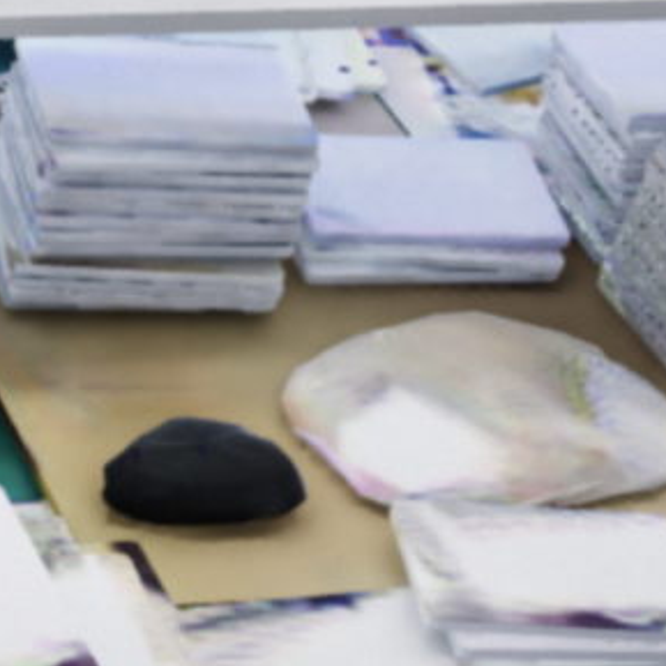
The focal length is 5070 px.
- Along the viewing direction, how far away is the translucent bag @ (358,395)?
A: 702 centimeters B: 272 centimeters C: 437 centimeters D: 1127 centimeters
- C
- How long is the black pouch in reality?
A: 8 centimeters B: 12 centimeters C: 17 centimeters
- C
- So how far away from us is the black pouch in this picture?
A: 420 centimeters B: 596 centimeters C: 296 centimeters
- A
